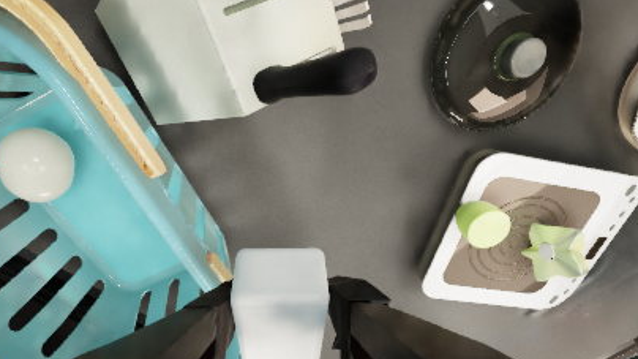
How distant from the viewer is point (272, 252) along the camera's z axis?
110 mm

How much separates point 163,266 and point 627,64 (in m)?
0.438

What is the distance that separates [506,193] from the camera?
0.305m

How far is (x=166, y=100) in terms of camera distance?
8.10 inches

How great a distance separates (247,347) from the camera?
0.111m

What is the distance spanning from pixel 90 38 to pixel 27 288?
0.192 metres

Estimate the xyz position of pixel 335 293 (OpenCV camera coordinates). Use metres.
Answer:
(0.005, 0.037, 0.106)

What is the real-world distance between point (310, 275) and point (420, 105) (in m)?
0.233

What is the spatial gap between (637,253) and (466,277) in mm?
219

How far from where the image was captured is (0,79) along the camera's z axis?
18.8 cm

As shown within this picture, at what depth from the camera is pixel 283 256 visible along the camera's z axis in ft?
0.357

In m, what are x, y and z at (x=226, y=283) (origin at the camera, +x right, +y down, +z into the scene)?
(-0.034, 0.038, 0.116)

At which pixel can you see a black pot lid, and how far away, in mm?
(523, 32), 274 mm

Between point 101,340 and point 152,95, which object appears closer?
point 152,95

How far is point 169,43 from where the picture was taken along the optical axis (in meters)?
0.163

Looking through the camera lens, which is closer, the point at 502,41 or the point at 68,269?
the point at 502,41

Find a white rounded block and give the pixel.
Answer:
(264, 310)

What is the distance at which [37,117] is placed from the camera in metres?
0.248

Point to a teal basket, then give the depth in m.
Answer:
(119,222), 0.288 m

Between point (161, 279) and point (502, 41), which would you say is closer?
point (502, 41)

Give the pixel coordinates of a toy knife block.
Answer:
(251, 13)
